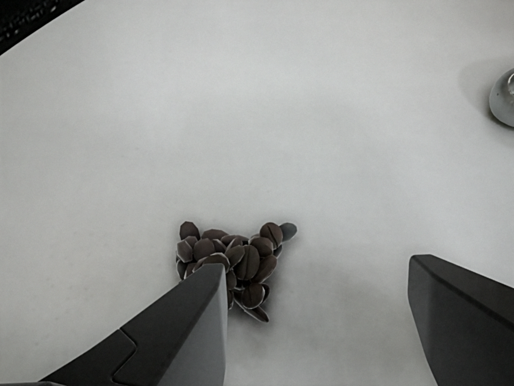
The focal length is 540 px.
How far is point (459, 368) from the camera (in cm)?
8.7
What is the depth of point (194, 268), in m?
0.148
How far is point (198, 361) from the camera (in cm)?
8.0
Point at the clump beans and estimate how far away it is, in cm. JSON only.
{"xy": [245, 254], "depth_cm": 15.0}
